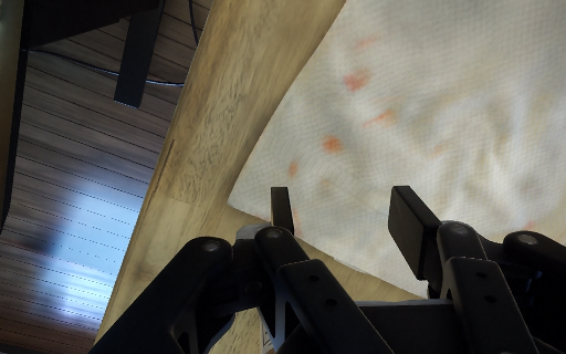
Query: Give the depth of pixel x=20, y=236 relative to the camera.
Result: 1348 mm
Query: If you measured from the camera, would pixel x=342, y=310 or pixel x=241, y=114 be closer?
Result: pixel x=342, y=310
Query: If I'm looking through this camera, how far away is pixel x=98, y=164?
Result: 1259 mm
Query: which is deeper pixel x=462, y=84 or pixel x=29, y=97
Result: pixel x=29, y=97
Query: How far is pixel x=545, y=198 from where the picture was taken?
Result: 363 mm
